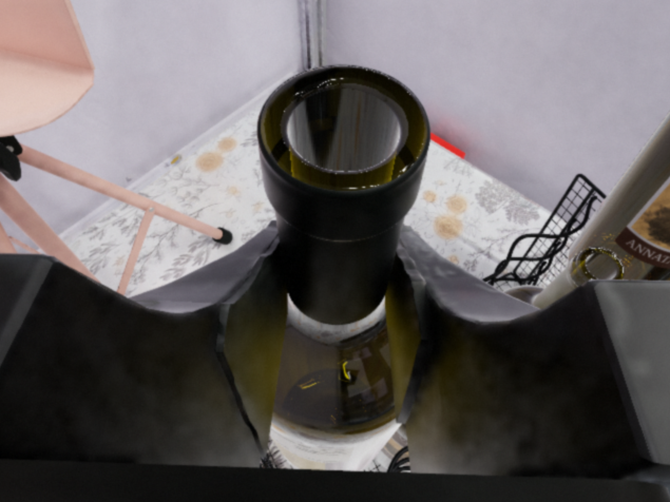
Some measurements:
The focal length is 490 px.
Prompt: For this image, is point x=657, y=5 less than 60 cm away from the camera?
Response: Yes.

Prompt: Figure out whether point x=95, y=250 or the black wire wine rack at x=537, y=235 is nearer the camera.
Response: The black wire wine rack at x=537, y=235.

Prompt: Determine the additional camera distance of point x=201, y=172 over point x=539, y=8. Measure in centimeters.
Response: About 16.9 cm.

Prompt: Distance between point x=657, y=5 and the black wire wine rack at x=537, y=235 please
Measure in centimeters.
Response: About 25.8 cm.

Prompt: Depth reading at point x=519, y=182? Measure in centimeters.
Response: About 72.5 cm.

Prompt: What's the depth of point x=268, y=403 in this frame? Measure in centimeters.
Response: About 11.9 cm.

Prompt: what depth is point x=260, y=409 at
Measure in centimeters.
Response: About 10.8 cm.

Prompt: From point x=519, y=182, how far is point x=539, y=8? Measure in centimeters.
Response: About 25.6 cm.

